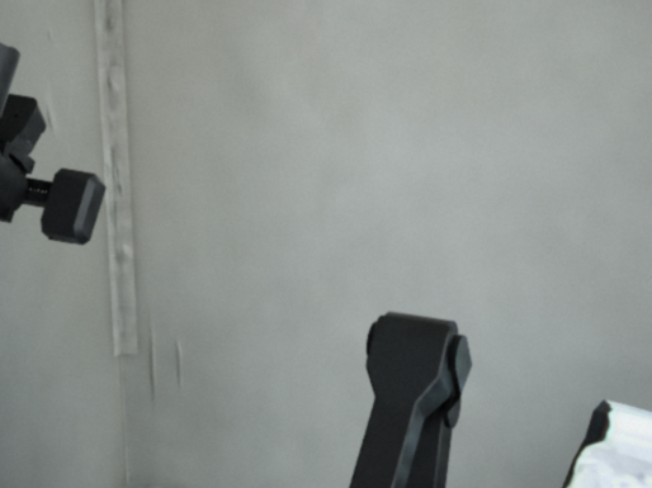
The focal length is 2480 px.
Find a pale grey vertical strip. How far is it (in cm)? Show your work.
Position in the image: (117, 176)
Edge pixels: (114, 126), (117, 185)
Span in pixels = √((117 - 114)² + (185 - 126)²) = 59 px
Actual span ≈ 6.8 cm
Distance from the camera = focal length · actual span / span in pixels = 2480 · 6.8 / 59 = 285.8 cm
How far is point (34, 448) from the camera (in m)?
2.671
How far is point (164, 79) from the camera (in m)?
2.668
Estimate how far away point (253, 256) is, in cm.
271.4
